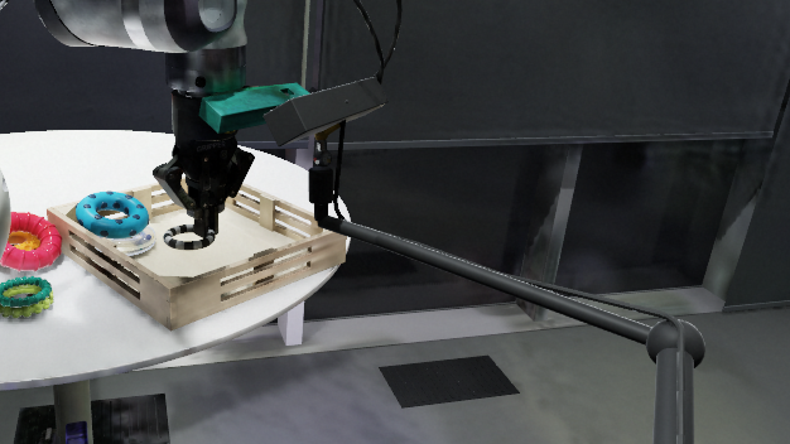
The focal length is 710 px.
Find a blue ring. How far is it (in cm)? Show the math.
Pixel: (117, 227)
Endpoints: (75, 215), (148, 215)
Apparent size = 148 - 75 = 73 px
Actual size ≈ 9.5 cm
Distance = focal length · actual size / apparent size = 710 · 9.5 / 73 = 92.4 cm
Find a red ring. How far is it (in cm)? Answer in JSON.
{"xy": [38, 259], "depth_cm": 88.6}
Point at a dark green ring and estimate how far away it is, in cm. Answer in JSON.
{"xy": [37, 283], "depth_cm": 83.2}
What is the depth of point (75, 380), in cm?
70.3
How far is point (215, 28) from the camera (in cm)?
66.8
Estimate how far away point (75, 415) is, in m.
1.202
